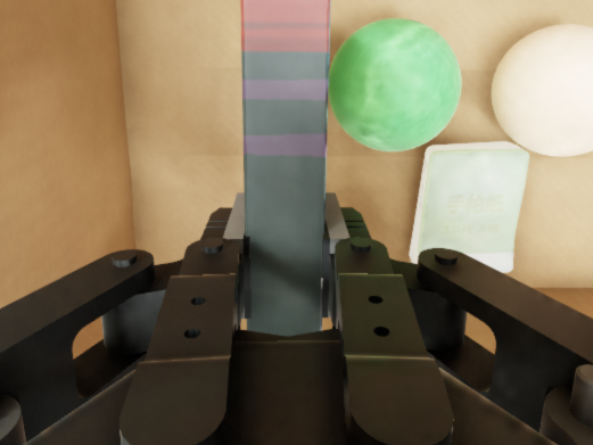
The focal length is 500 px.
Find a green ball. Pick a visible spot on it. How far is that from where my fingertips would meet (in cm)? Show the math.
Where the fingertips would meet: at (286, 231), depth ≈ 15.4 cm
Green ball: at (387, 89), depth ≈ 21.1 cm
Ahead = object depth − fingertip depth = 21.1 − 15.4 = 5.7 cm
Right of the fingertips ≈ 4.1 cm
Down from the fingertips ≈ -5.0 cm
Distance = √(ahead² + right² + down²) = √(5.7² + 4.1² + (-5.0)²) = 8.6 cm
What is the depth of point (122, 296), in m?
0.101
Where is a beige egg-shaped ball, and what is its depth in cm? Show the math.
Position in the image: (549, 98)
Edges: (565, 23), (565, 155)
Size in the image = 155 − 23 = 132 px
Real size ≈ 6.0 cm
Distance = focal length × real size ÷ size in the image = 500 × 6.0 ÷ 132 = 22.7 cm
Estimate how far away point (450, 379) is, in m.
0.076
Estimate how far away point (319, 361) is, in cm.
7.9
